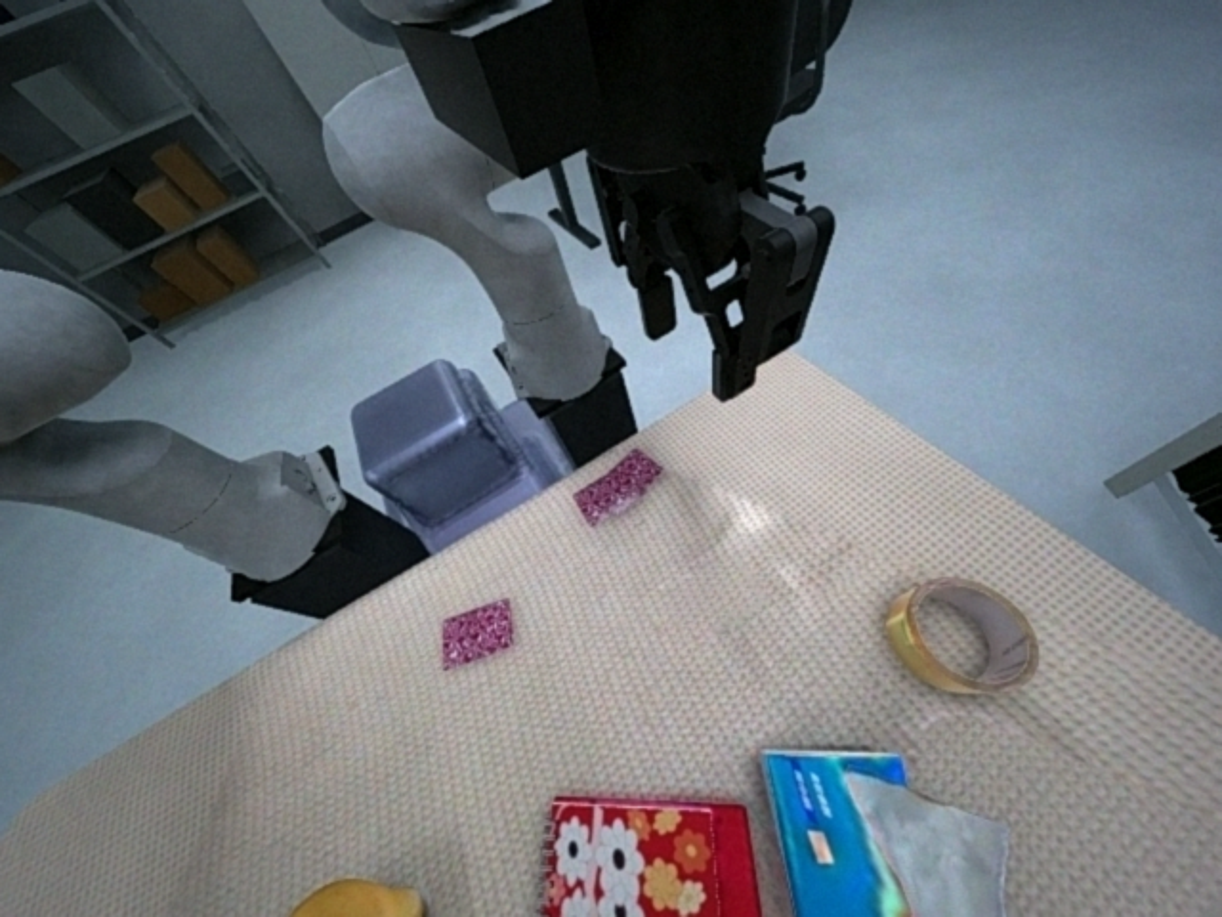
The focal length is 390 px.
### How far from the yellow tape roll at pixel 1014,656 is the pink patterned square at pixel 493,619, in centimetres? Just the number.
48.9

### For a two-finger grasp, how wide is the pink patterned square at pixel 493,619, in centimetres? Just the number.
5.6

### For the yellow tape roll and the pink patterned square at pixel 493,619, whose distance to the camera is larger?
pink patterned square

